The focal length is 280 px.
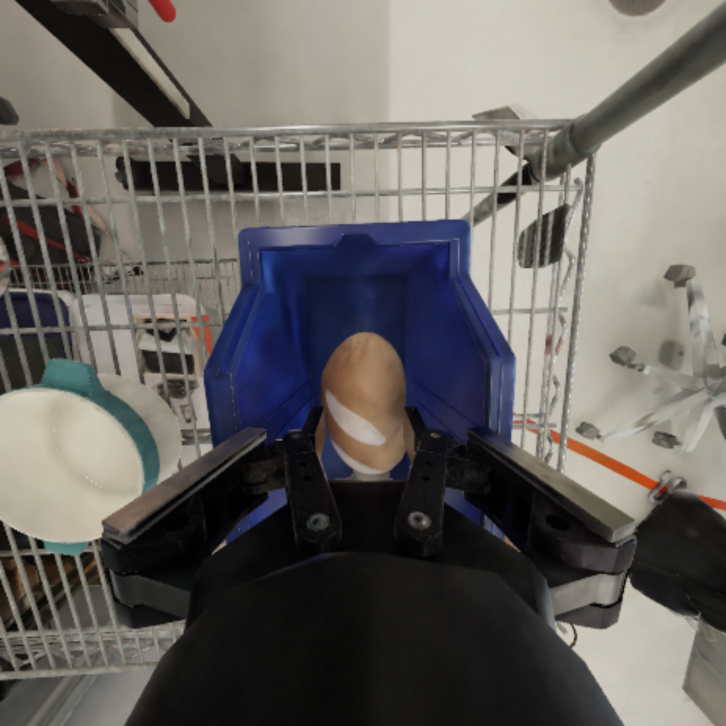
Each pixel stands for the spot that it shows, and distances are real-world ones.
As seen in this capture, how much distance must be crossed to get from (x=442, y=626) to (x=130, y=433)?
0.818 feet

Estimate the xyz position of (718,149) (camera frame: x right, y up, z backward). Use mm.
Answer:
(1131, 681, -885)

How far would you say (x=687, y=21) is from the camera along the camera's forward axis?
2.659 feet

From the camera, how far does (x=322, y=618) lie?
0.033 meters

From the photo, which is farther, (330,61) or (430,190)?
(330,61)

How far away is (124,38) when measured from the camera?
0.259 m

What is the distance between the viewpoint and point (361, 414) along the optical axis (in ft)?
0.556

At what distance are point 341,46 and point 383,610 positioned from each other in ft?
3.985

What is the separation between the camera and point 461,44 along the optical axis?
0.803 m

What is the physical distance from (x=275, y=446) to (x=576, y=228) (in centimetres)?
118.9

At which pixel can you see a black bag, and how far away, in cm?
[687,560], 99.9 cm

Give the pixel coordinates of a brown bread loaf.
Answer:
(363, 367)

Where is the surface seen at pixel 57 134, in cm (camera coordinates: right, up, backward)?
(-23.6, 17.7, -21.2)

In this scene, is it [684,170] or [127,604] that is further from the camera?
[684,170]

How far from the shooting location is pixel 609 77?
83.3cm

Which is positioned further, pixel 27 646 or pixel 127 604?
pixel 27 646

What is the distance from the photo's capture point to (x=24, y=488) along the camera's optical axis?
0.231 m

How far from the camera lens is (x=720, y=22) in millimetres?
129

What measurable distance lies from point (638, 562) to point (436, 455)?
1.614 metres
